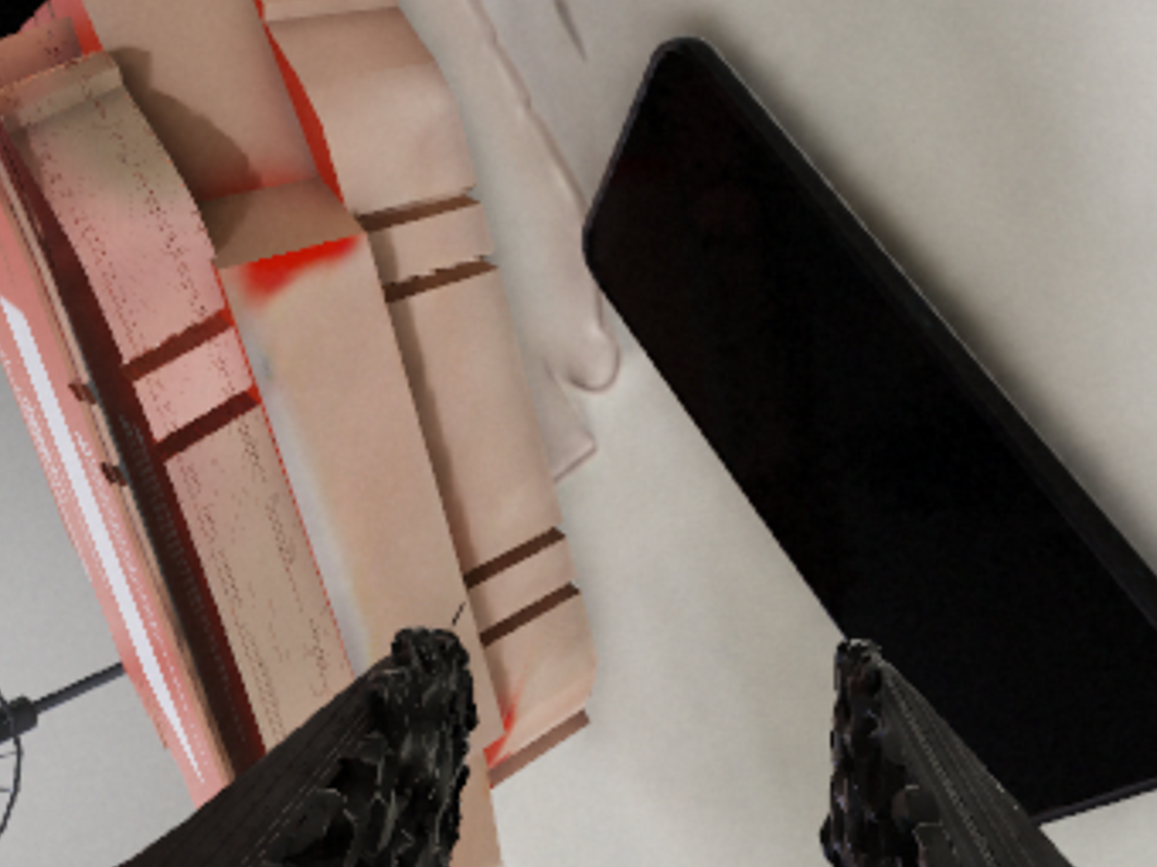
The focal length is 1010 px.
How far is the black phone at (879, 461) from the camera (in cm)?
19.6
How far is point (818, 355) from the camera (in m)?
0.200
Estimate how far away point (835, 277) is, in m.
0.190
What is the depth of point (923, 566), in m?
0.196
